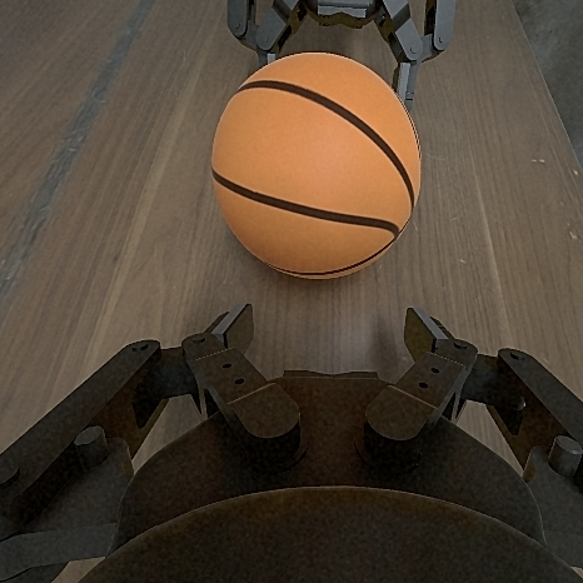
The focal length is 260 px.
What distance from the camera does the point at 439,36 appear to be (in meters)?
0.154

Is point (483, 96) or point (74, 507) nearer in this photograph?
point (74, 507)

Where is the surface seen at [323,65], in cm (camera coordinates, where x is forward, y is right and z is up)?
(10.2, 1.5, 9.2)

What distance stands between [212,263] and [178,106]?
0.180 m

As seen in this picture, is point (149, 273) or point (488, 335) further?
point (149, 273)

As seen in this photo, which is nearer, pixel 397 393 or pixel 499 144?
pixel 397 393

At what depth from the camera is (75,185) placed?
0.247 m

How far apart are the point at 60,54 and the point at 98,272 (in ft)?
0.908

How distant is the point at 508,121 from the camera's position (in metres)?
0.235

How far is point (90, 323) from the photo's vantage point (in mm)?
203

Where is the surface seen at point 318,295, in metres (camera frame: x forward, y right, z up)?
(0.192, 0.023, -0.003)

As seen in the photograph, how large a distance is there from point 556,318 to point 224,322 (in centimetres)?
23.0

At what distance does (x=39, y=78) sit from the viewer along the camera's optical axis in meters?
0.300

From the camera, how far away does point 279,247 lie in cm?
12.5

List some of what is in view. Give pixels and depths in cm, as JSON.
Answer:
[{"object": "orange ball", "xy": [323, 182], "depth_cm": 10.1}]

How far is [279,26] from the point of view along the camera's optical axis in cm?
16.9

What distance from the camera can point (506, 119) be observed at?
0.237m

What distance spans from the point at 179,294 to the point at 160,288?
0.015 meters
